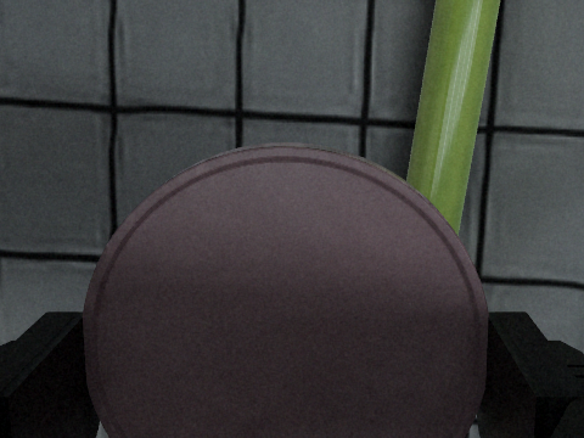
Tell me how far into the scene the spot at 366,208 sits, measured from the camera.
12.6 cm

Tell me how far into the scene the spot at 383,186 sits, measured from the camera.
12.5 cm

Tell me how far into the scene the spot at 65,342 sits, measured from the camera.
12.2 cm

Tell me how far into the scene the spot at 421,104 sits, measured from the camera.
23.0 cm

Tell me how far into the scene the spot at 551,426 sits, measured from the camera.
9.8 cm

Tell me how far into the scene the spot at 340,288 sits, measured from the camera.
12.9 cm

